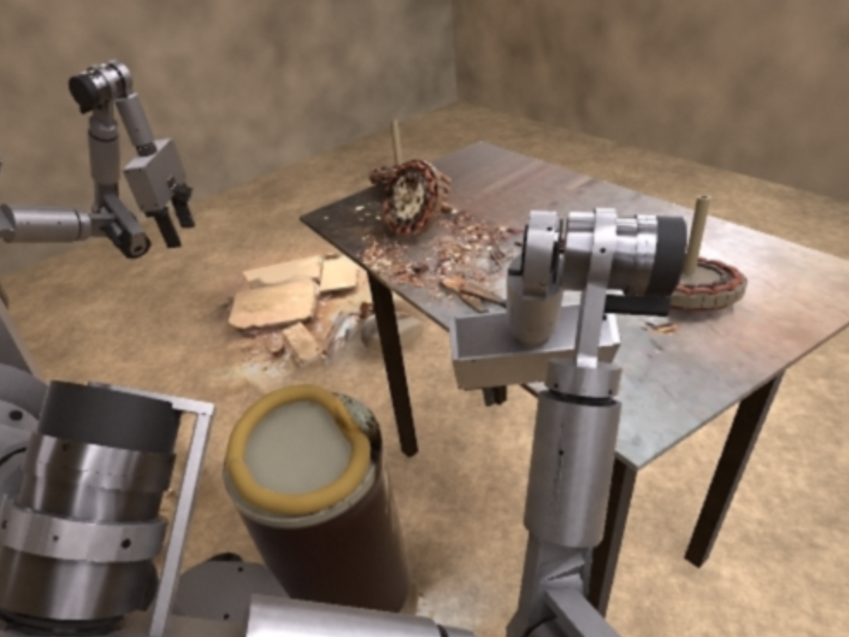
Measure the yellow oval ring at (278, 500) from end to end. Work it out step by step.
True size ≈ 28.1 cm
Edges: (239, 492), (349, 415)
Size in pixels = √((349 − 239)² + (492 − 415)²) = 134 px
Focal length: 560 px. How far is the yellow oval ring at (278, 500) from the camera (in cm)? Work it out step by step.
Depth = focal length × true size / size in pixels = 560 × 28.1 / 134 = 117.4 cm
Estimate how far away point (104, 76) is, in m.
0.924
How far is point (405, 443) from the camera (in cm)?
183.2
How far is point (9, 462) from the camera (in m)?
0.336
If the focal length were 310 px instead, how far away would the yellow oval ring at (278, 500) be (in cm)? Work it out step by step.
Depth = focal length × true size / size in pixels = 310 × 28.1 / 134 = 65.0 cm
